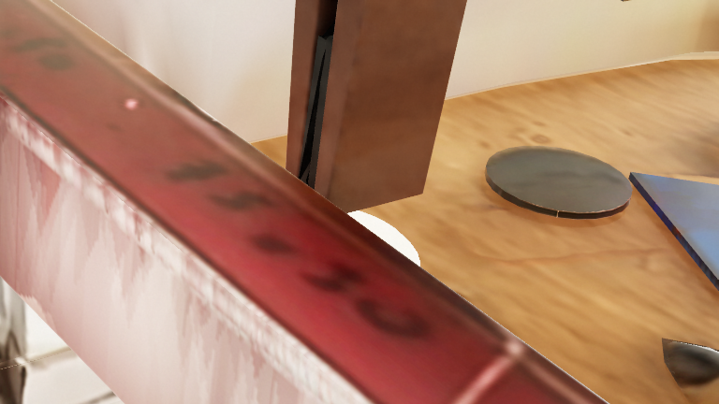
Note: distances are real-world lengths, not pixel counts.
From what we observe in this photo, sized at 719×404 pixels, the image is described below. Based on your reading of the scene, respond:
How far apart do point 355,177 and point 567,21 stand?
133mm

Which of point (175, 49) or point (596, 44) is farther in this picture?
point (596, 44)

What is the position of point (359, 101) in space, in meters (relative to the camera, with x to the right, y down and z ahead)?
(0.000, -0.019, 0.297)

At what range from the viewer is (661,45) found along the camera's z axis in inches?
17.68

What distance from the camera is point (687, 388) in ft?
0.988

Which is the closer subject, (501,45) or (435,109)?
(435,109)

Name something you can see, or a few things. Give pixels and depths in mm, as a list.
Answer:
- dark grey round disc [595, 180]: 375 mm

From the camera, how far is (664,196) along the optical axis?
0.371 meters

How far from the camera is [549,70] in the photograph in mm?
426

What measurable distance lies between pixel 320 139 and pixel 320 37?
0.020m

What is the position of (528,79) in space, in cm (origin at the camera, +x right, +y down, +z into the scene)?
(4.7, -3.4, 42.5)

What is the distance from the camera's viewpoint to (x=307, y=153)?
0.309 metres

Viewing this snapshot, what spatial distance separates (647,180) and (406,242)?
78 millimetres

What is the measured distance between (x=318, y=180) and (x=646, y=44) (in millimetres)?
170

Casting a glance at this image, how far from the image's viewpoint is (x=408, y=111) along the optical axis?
1.009 ft

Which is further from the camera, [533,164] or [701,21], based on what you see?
[701,21]

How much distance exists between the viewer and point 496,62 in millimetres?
410

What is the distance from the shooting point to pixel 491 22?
0.400 meters
